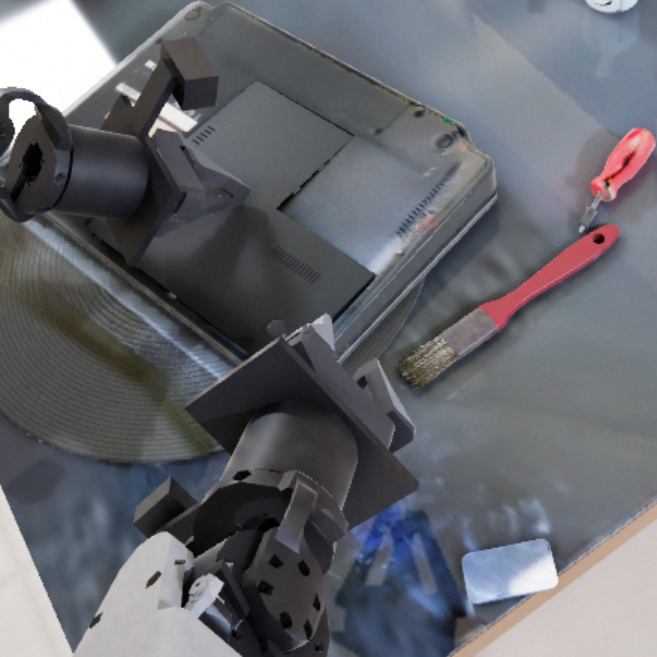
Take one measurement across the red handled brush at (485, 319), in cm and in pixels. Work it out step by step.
Physical span ≈ 19.1 cm
Edges: (404, 378), (616, 226)
Span in the image = √((616 - 404)² + (378 - 226)²) = 261 px
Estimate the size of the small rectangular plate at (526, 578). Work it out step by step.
Physical span ≈ 5.3 cm
Edges: (465, 580), (553, 562)
Span in the image = √((553 - 465)² + (580 - 562)²) = 90 px
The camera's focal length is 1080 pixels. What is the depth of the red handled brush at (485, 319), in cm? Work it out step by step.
Depth = focal length · physical span / span in the image = 1080 · 19.1 / 261 = 79.0 cm
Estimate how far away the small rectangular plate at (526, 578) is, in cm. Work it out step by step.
Depth = focal length · physical span / span in the image = 1080 · 5.3 / 90 = 63.6 cm
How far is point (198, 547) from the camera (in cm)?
47.5
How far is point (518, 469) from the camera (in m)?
0.69
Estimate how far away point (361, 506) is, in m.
0.54
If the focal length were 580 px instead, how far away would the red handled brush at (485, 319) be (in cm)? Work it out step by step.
Depth = focal length · physical span / span in the image = 580 · 19.1 / 261 = 42.4 cm
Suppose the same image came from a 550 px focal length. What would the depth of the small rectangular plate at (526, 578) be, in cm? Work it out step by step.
Depth = focal length · physical span / span in the image = 550 · 5.3 / 90 = 32.4 cm
